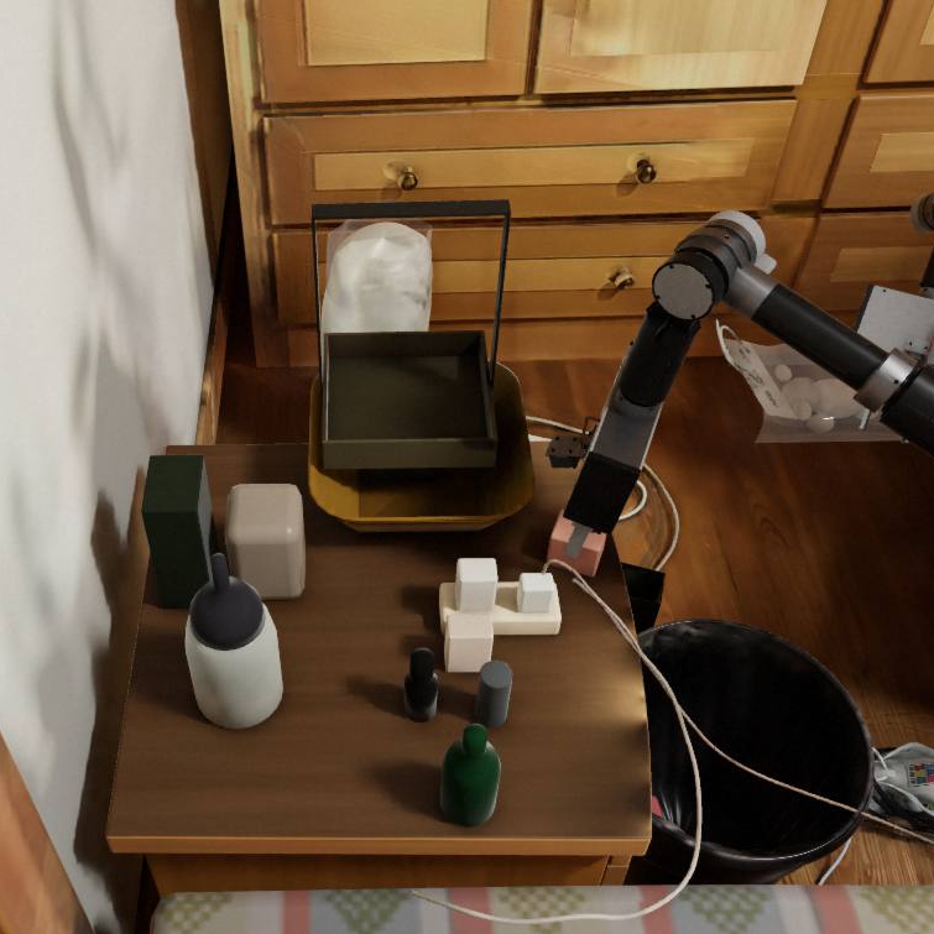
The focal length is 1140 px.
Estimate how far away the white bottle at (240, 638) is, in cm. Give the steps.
True size ≈ 7.7 cm
Edges: (185, 645), (276, 635)
Apparent size = √((276 - 185)² + (645 - 635)²) = 92 px
Depth = focal length · true size / apparent size = 1140 · 7.7 / 92 = 95.4 cm
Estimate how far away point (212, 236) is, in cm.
201.3
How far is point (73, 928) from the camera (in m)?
0.771
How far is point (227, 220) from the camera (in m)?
2.161
